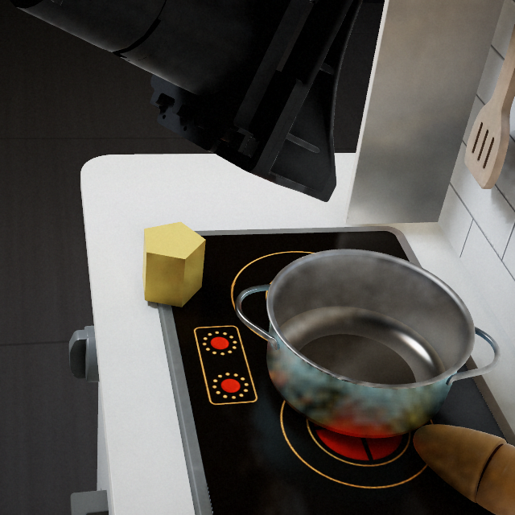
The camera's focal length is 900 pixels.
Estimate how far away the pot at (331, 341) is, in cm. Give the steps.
True size ≈ 12.5 cm
Edge pixels: (300, 257), (429, 420)
Size in pixels = √((429 − 300)² + (420 − 257)²) = 208 px
Depth = focal length × true size ÷ size in pixels = 900 × 12.5 ÷ 208 = 54.1 cm
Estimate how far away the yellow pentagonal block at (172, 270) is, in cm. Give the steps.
True size ≈ 5.3 cm
Edge pixels: (171, 304), (175, 223)
Size in pixels = √((175 − 171)² + (304 − 223)²) = 81 px
Depth = focal length × true size ÷ size in pixels = 900 × 5.3 ÷ 81 = 58.9 cm
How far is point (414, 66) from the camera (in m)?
0.616
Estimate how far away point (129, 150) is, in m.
1.805
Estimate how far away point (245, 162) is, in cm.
43.7
